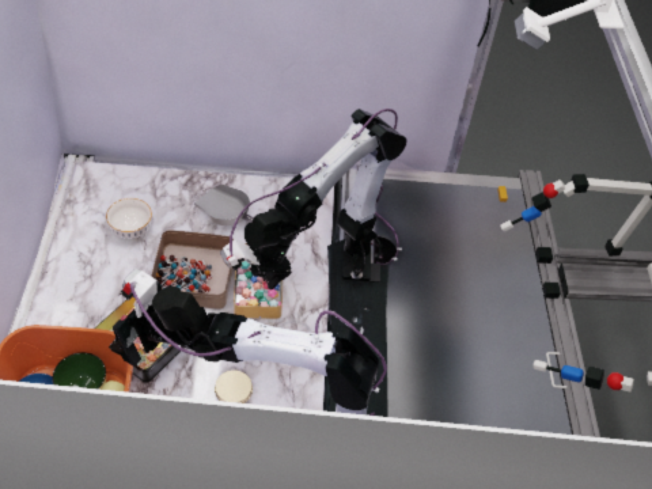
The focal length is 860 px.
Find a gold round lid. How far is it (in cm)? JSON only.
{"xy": [232, 389], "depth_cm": 190.5}
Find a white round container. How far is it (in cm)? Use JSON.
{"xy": [131, 222], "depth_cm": 220.5}
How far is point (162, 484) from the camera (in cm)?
113.0
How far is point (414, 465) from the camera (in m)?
1.021
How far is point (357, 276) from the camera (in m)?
2.118
